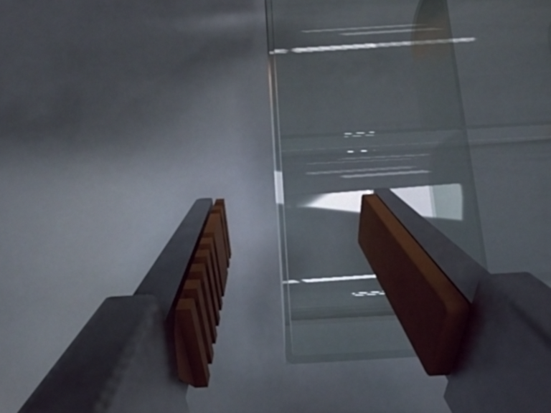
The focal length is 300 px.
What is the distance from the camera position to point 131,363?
29mm

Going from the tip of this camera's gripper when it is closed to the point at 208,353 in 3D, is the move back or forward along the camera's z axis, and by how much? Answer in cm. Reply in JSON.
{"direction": "back", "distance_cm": 2.8}

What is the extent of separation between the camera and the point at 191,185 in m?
0.120

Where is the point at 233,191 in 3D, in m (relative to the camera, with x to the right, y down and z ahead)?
(-0.017, -0.006, 0.120)

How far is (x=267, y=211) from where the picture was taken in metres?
0.119

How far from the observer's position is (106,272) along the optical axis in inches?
4.56

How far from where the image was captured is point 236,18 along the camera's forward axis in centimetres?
13.1

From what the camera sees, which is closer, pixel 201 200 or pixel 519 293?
pixel 519 293

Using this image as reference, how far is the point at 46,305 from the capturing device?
0.375 ft

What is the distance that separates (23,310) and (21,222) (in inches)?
1.32

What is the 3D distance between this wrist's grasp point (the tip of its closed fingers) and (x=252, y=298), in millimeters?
51

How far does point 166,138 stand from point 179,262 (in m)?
0.087

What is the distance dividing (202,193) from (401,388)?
10.4 cm

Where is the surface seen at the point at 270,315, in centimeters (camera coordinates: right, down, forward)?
(-0.2, 4.1, 11.3)

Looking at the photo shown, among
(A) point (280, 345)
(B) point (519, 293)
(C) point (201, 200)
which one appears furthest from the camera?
(A) point (280, 345)

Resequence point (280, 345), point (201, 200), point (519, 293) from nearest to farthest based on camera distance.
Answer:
point (519, 293) → point (201, 200) → point (280, 345)

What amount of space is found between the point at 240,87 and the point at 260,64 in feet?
0.045

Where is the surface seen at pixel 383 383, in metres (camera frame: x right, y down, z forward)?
(0.040, 0.065, 0.110)

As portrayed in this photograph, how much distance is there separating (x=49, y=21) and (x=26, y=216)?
8.6 centimetres

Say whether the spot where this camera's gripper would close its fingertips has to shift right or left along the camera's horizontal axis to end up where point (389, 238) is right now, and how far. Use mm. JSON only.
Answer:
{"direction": "right", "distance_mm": 17}

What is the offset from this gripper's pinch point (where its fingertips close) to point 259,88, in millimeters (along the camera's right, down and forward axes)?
(-11, -54, 50)

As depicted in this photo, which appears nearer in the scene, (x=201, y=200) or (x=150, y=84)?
(x=201, y=200)

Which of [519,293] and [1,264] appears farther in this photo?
[1,264]

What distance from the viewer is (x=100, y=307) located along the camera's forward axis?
35 millimetres

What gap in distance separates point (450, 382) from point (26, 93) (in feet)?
0.560

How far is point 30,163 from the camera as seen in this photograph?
0.400 feet

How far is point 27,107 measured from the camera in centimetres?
12.5
